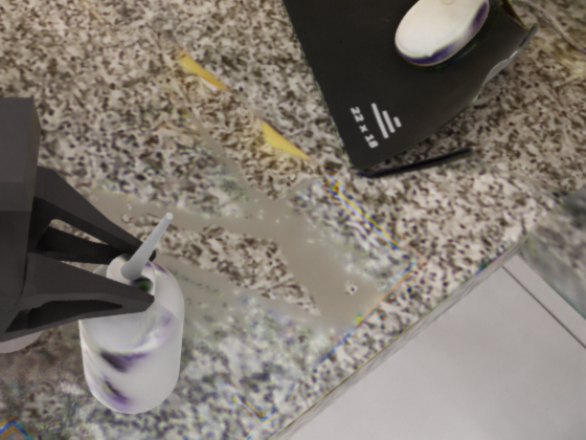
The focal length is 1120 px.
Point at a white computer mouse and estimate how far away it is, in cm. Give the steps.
Location: (447, 33)
Endpoints: (418, 1), (463, 46)
Size in the image = √((463 - 418)² + (46 - 1)²) = 64 px
Physical size ≈ 5.1 cm
Depth = focal length × physical size / size in the image = 1120 × 5.1 / 64 = 89.2 cm
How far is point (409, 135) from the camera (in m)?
0.831
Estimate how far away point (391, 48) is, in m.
0.891
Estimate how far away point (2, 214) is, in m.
0.533
